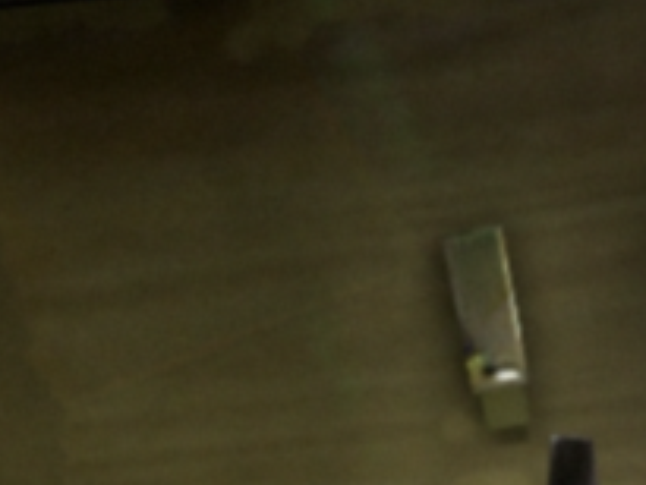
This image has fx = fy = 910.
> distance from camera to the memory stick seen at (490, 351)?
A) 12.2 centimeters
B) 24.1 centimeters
B)
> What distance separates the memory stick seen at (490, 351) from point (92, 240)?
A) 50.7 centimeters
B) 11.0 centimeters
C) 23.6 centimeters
B)
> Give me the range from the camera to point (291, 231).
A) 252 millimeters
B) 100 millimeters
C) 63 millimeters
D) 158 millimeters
A)
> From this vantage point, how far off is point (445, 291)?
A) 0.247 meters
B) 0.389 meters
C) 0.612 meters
A)
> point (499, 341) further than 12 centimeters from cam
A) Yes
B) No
A)
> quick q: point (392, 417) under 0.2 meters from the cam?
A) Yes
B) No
B)
